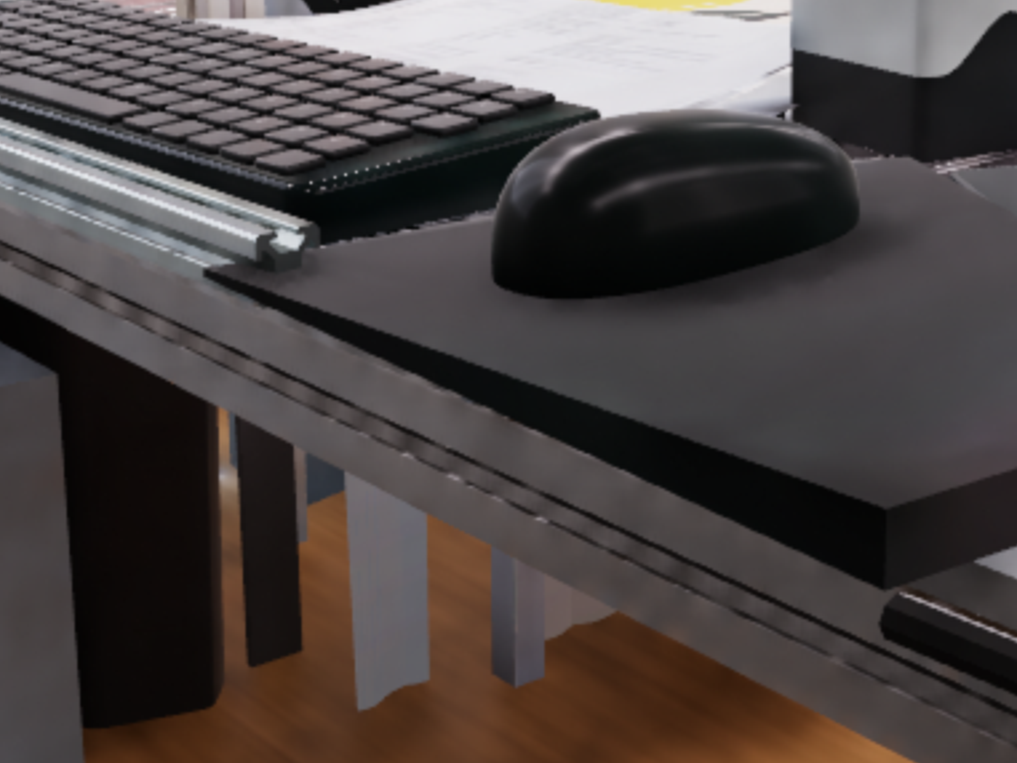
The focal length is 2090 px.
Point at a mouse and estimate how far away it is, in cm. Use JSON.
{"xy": [647, 230], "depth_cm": 49.3}
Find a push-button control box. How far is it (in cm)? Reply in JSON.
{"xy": [882, 68], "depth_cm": 67.2}
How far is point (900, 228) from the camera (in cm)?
53.1
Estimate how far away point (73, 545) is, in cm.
205.3
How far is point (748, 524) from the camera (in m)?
0.38
